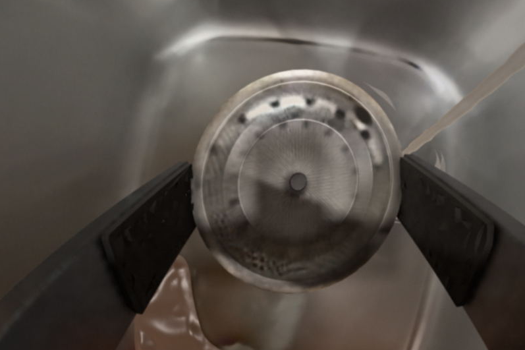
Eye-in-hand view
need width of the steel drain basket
roughly 7.3 centimeters
